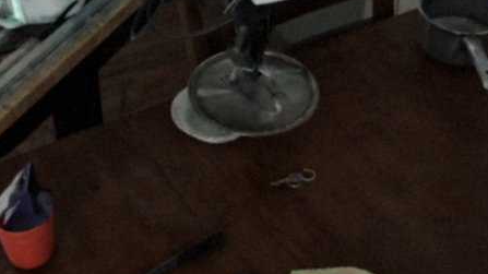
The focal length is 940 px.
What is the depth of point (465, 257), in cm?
125.6
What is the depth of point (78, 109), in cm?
163.3
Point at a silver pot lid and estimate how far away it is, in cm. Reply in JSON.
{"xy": [259, 112], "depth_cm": 134.2}
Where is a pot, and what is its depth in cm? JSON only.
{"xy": [450, 18], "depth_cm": 164.5}
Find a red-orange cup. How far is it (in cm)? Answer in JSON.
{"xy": [22, 251], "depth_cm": 118.5}
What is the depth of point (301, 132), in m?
1.432
